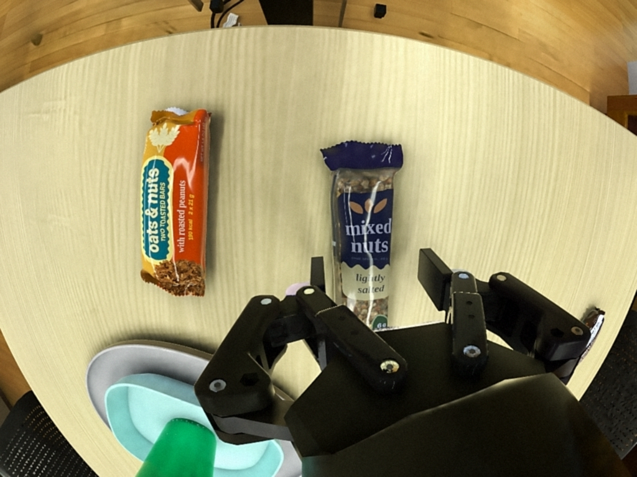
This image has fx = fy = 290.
distance the orange snack bar at (175, 262) to pixel (272, 282) ... 67 millimeters
the orange snack bar at (175, 262) z-depth ... 161 millimeters
pixel (464, 362) to pixel (211, 343) dist ... 195 millimeters
depth to pixel (272, 282) ... 193 millimeters
Euclidean pixel (501, 112)–pixel (159, 199) ... 230 millimeters
depth reading for pixel (464, 362) ... 68 millimeters
pixel (211, 343) or pixel (400, 141) nearer camera ... pixel (400, 141)
